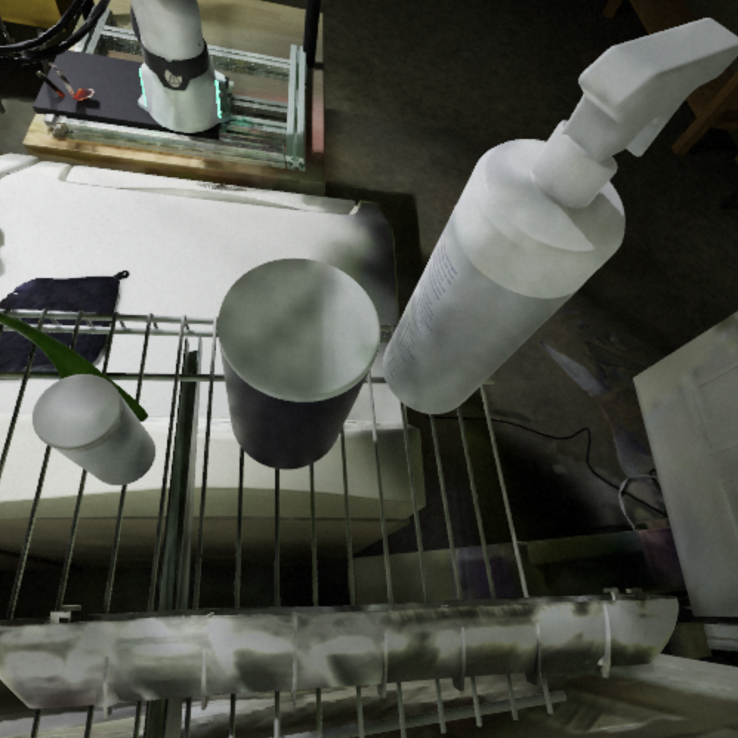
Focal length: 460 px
Between the tall white bottle at 558,240 and the white small canister at 102,426, the object deeper in the scene is the white small canister.
Seen from the camera, the dark blue cylindrical canister at 274,342 lies at a depth of 9.0 inches.
From the camera's viewpoint, the farther of point 562,567 and point 303,632 is point 562,567.
Measured from the camera, the closer of point 531,432 and point 400,638 is point 400,638.
